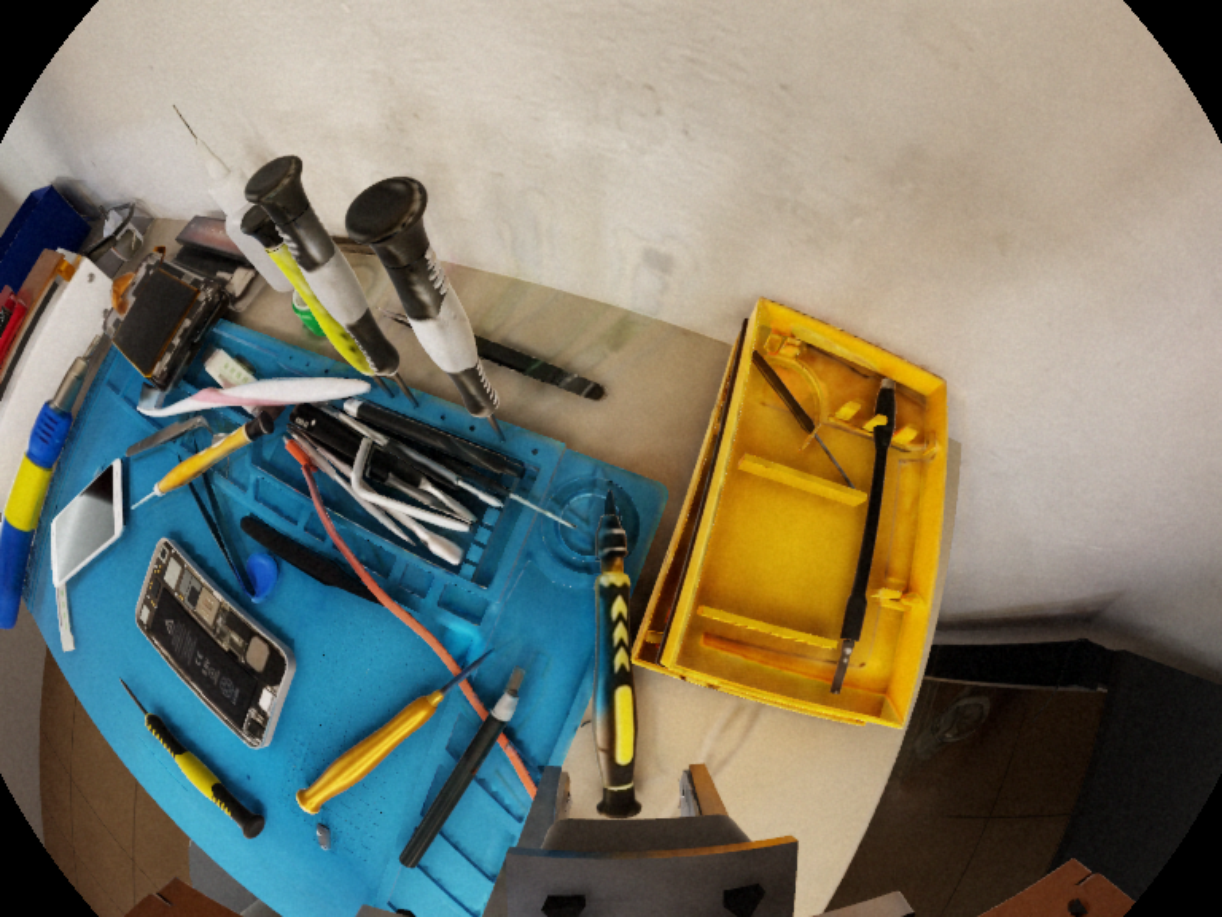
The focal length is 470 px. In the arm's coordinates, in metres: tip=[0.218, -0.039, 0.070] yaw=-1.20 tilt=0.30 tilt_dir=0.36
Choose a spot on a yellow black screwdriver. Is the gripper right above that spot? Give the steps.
Yellow black screwdriver: pixel (619, 714)
Where the gripper would land: (621, 749)
Error right in the image ~ -0.001 m
Error up in the image ~ 0.015 m
Image right, in the arm's axes = (cos(yaw), sin(yaw)) = (cos(-1.20), sin(-1.20)) = (0.362, -0.932)
Image up, in the arm's axes = (-sin(yaw), cos(yaw)) = (0.932, 0.362)
Move = error right * image right + error up * image up = -0.001 * (0.362, -0.932) + 0.015 * (0.932, 0.362) = (0.014, 0.006) m
Goal = tip + move = (0.218, -0.039) + (0.014, 0.006) = (0.232, -0.033) m
Length of the move = sqrt(0.014**2 + 0.006**2) = 0.015 m
Lined up (within 0.02 m)? 0.015 < 0.02, so yes
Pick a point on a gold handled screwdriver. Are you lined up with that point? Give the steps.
Gold handled screwdriver: pixel (344, 764)
Where the gripper would land: (621, 749)
Error right in the image ~ -0.114 m
Error up in the image ~ -0.021 m
Image right, in the arm's axes = (cos(yaw), sin(yaw)) = (cos(-1.20), sin(-1.20)) = (0.362, -0.932)
Image up, in the arm's axes = (-sin(yaw), cos(yaw)) = (0.932, 0.362)
Move = error right * image right + error up * image up = -0.114 * (0.362, -0.932) + (-0.021) * (0.932, 0.362) = (-0.061, 0.099) m
Goal = tip + move = (0.218, -0.039) + (-0.061, 0.099) = (0.157, 0.060) m
Length of the move = sqrt((-0.061)**2 + 0.099**2) = 0.116 m
Lined up (within 0.02 m)? 0.116 >= 0.02, so no
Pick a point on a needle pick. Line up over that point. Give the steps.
Needle pick: pixel (463, 470)
Where the gripper would land: (621, 749)
Error right in the image ~ -0.066 m
Error up in the image ~ 0.111 m
Image right, in the arm's axes = (cos(yaw), sin(yaw)) = (cos(-1.20), sin(-1.20)) = (0.362, -0.932)
Image up, in the arm's axes = (-sin(yaw), cos(yaw)) = (0.932, 0.362)
Move = error right * image right + error up * image up = -0.066 * (0.362, -0.932) + 0.111 * (0.932, 0.362) = (0.080, 0.102) m
Goal = tip + move = (0.218, -0.039) + (0.080, 0.102) = (0.298, 0.063) m
Length of the move = sqrt(0.080**2 + 0.102**2) = 0.130 m
Lined up before the move (within 0.02 m)? 0.130 >= 0.02, so no
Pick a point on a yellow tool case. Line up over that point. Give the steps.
Yellow tool case: pixel (783, 532)
Where the gripper would land: (621, 749)
Error right in the image ~ 0.061 m
Error up in the image ~ 0.080 m
Image right, in the arm's axes = (cos(yaw), sin(yaw)) = (cos(-1.20), sin(-1.20)) = (0.362, -0.932)
Image up, in the arm's axes = (-sin(yaw), cos(yaw)) = (0.932, 0.362)
Move = error right * image right + error up * image up = 0.061 * (0.362, -0.932) + 0.080 * (0.932, 0.362) = (0.097, -0.028) m
Goal = tip + move = (0.218, -0.039) + (0.097, -0.028) = (0.315, -0.067) m
Length of the move = sqrt(0.097**2 + (-0.028)**2) = 0.101 m
Lined up before the move (within 0.02 m)? 0.101 >= 0.02, so no
